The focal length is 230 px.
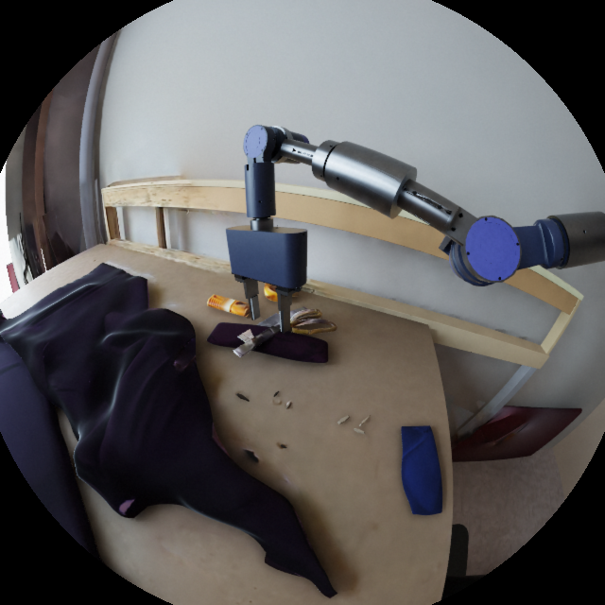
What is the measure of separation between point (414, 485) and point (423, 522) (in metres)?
0.060

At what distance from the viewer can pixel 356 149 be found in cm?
21.8

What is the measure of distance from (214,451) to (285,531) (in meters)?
0.124

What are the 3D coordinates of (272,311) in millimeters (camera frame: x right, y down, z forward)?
(-69, 21, 518)

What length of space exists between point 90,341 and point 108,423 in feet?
0.639

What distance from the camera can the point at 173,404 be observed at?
24.4cm

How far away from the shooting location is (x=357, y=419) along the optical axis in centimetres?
31.0

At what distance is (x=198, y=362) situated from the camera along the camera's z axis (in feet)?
1.178

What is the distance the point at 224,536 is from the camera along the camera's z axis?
0.471 ft

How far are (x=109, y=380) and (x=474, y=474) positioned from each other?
193.7 centimetres

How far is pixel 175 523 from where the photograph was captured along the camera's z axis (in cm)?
14.0

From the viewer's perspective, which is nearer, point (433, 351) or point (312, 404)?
point (312, 404)

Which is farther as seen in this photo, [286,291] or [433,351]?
[433,351]

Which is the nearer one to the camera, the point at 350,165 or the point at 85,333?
the point at 350,165

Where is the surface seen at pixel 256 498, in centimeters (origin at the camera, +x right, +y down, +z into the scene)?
(-4.9, 21.0, 17.5)

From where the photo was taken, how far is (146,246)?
0.745 meters

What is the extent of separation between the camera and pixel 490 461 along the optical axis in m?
0.960
